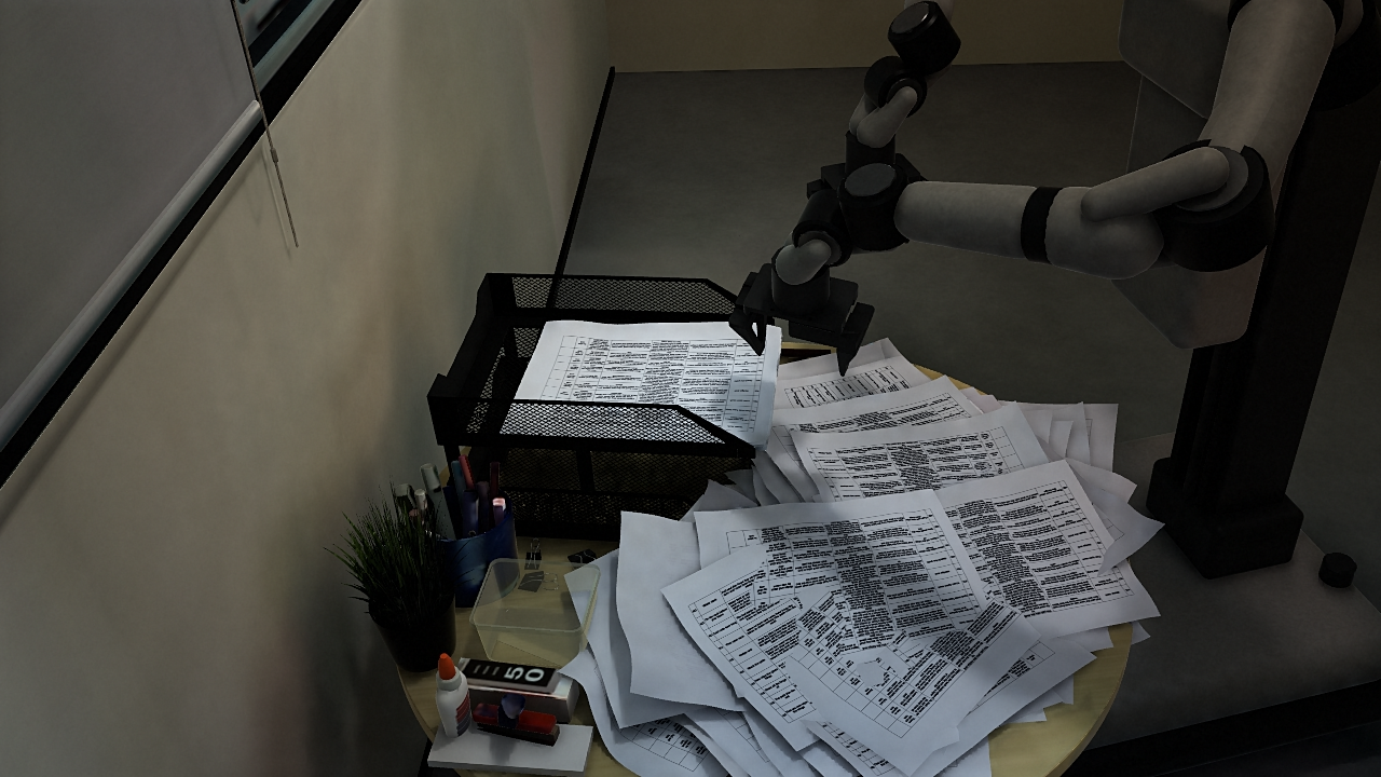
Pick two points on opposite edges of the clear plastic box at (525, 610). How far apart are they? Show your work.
Actual span ≈ 11.9 cm
Edge pixels: (473, 607), (592, 616)
Span in the image = √((592 − 473)² + (616 − 607)²) = 119 px
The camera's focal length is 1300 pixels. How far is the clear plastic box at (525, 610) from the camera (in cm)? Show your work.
Depth = focal length × actual span ÷ span in the image = 1300 × 11.9 ÷ 119 = 130.0 cm
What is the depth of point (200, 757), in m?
1.072
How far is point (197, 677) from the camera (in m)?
1.068
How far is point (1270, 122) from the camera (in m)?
1.004
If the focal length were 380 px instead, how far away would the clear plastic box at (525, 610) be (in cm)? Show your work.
Depth = focal length × actual span ÷ span in the image = 380 × 11.9 ÷ 119 = 38.0 cm
